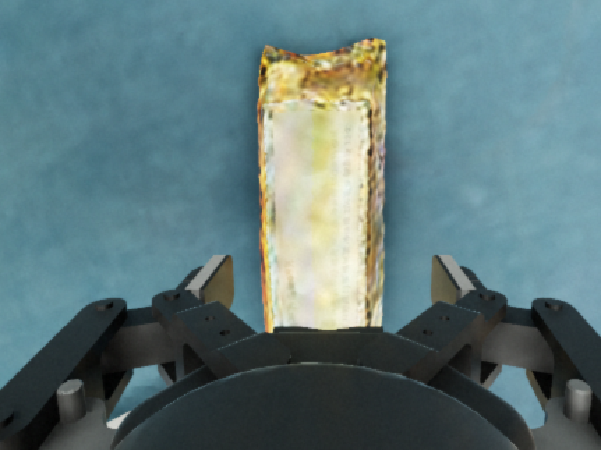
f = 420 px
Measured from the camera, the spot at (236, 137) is 22.2 centimetres away.
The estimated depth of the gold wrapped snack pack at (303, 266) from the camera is 20.7 centimetres.
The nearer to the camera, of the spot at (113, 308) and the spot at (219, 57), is the spot at (113, 308).
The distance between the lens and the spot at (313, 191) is 19.6 centimetres.
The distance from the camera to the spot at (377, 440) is 4.6 centimetres.
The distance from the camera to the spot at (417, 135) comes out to 21.3 centimetres.
